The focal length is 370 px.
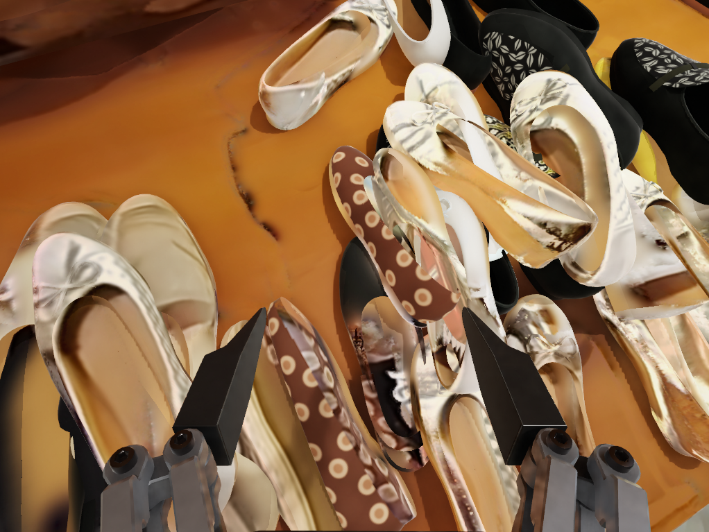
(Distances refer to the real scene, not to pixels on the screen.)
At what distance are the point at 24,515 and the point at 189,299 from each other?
17.4cm

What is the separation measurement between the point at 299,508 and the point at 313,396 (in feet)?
0.295

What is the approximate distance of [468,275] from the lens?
316mm

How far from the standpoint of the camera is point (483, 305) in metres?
0.308

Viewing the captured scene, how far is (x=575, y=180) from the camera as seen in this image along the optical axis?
0.363 metres

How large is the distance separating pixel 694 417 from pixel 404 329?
0.273 m

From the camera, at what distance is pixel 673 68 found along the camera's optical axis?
0.398 metres

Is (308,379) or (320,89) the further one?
(320,89)

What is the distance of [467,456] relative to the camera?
334 millimetres

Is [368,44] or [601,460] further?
[368,44]

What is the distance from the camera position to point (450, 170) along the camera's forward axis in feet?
1.130

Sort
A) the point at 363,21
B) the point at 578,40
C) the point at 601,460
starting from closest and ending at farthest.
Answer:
1. the point at 601,460
2. the point at 578,40
3. the point at 363,21

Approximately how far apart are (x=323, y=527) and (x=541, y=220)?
1.020 feet

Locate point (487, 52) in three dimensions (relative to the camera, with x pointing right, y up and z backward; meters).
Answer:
(0.149, 0.239, -0.415)

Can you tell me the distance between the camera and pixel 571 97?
13.73 inches

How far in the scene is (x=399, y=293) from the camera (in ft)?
1.096

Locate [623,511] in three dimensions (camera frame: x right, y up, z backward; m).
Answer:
(0.055, -0.050, -0.076)
